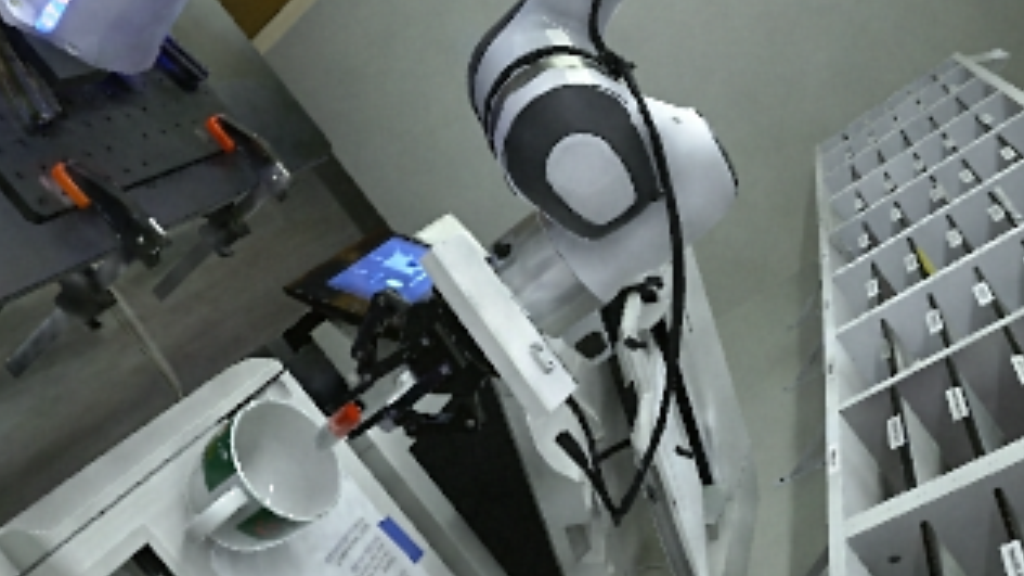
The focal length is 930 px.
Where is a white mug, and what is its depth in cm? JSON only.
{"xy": [261, 483], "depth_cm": 88.4}
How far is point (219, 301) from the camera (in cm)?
252.0
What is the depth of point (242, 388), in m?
0.955
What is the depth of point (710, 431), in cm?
127.2
